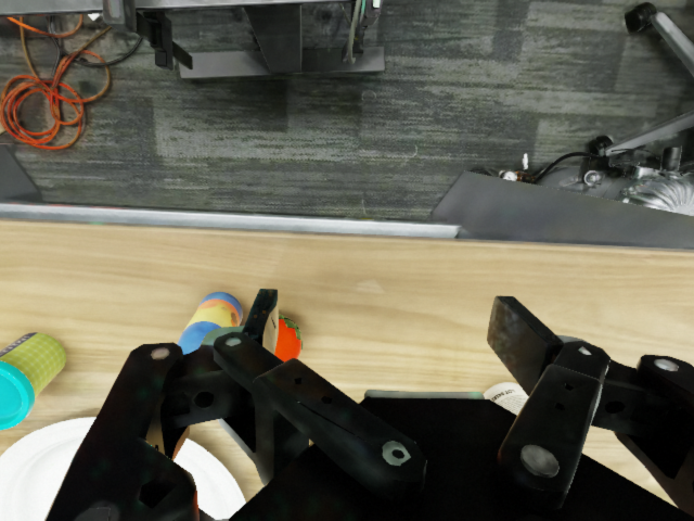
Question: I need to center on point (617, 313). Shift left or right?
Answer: Pretty sure it's right.

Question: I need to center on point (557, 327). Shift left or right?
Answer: Pretty sure it's right.

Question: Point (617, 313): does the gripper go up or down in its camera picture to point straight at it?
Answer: It has to go down to point at point (617, 313).

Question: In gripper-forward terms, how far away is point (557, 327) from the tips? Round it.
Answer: Roughly 5 in ahead of the tips.

